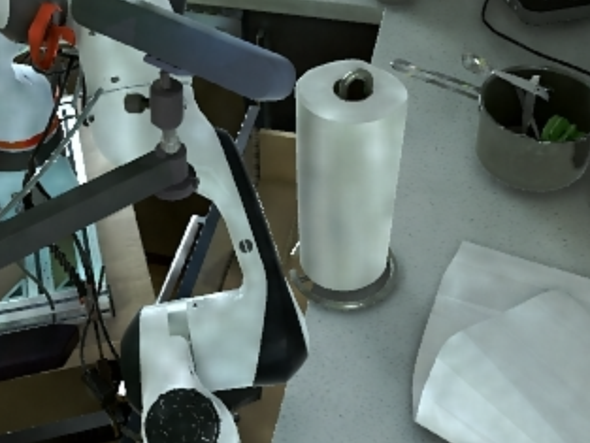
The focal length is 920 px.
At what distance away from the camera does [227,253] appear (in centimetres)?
141.7

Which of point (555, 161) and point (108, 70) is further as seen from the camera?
point (555, 161)

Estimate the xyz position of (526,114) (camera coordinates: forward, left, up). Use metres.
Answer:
(1.333, -0.331, 0.154)

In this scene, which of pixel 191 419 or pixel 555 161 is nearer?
pixel 191 419

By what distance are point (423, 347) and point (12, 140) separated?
0.664 meters

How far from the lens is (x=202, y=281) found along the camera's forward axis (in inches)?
50.43

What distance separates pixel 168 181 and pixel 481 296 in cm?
58.7

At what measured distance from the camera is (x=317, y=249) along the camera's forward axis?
112.3 cm

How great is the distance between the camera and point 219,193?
0.894 meters

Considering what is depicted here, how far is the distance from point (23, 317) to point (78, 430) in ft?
2.210

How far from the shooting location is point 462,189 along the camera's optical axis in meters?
1.310

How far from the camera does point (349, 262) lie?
3.691 feet

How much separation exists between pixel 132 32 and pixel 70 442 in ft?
4.840

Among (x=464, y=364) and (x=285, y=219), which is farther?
(x=285, y=219)

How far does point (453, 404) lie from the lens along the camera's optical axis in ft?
3.237

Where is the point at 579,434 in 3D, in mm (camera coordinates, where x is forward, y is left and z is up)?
(970, -292, -219)

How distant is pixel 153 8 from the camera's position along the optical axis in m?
0.626
